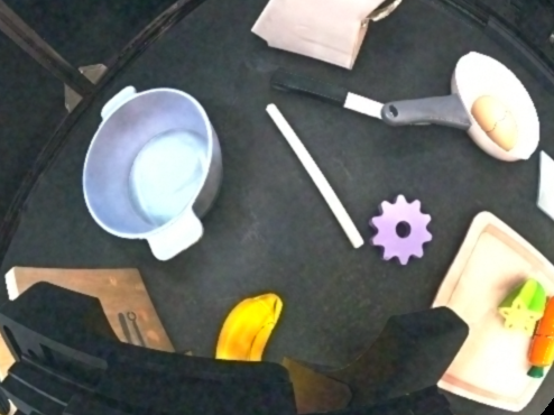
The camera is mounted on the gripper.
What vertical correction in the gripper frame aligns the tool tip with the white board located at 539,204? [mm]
up: 80mm
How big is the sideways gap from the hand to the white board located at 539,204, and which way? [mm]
right: 306mm
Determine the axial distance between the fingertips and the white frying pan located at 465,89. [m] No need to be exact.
0.10m
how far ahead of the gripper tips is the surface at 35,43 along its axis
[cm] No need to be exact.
8cm
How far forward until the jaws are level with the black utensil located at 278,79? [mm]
126mm
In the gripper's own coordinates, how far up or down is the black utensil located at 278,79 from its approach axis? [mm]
up: 182mm
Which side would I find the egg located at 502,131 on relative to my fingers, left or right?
right
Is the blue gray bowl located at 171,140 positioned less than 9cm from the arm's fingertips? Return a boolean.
false
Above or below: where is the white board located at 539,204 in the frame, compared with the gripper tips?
above
